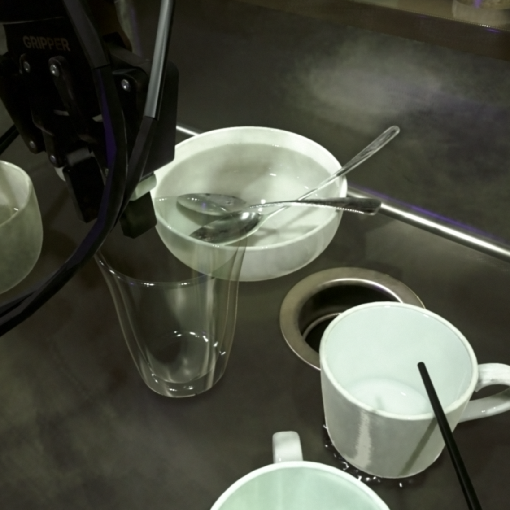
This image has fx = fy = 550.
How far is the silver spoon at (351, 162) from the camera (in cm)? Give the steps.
True size ≈ 9.3 cm
Endpoints: (307, 197), (398, 127)
Size in the image = √((398 - 307)² + (197 - 127)²) = 115 px
Distance = focal length · true size / size in the image = 550 · 9.3 / 115 = 44.5 cm
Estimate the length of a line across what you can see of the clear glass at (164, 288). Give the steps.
True size ≈ 12.7 cm
Endpoints: (150, 388), (178, 196)
Size in the image = √((178 - 150)² + (388 - 196)²) = 194 px
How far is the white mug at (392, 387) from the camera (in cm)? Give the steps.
True size ≈ 10.9 cm
Endpoints: (325, 441), (461, 333)
Size in the image = √((461 - 325)² + (441 - 333)²) = 174 px
Distance = focal length · true size / size in the image = 550 · 10.9 / 174 = 34.5 cm
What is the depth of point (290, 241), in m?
0.40
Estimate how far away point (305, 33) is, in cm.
47.9
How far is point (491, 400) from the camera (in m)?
0.33
